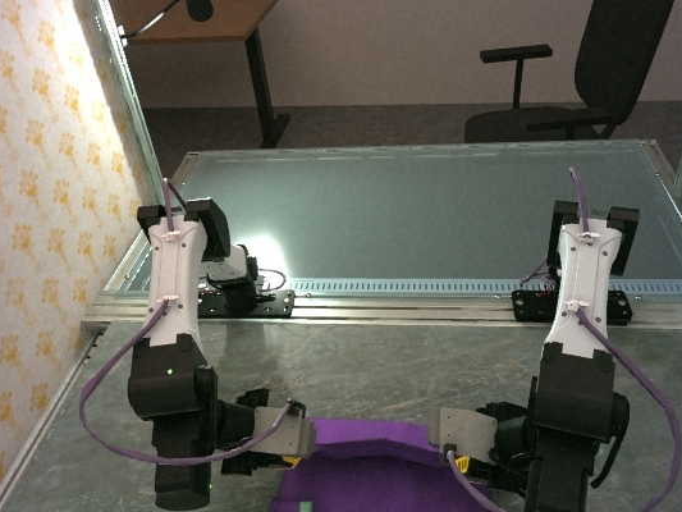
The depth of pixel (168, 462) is 57.6 centimetres.
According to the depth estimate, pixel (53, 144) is 112.9 centimetres from the camera.
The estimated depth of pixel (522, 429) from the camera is 66.9 centimetres.
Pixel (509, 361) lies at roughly 102.2 centimetres from the camera.
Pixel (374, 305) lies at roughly 116.7 centimetres from the camera.
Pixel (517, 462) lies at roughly 67.5 centimetres from the camera.
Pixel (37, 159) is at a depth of 108.5 centimetres.
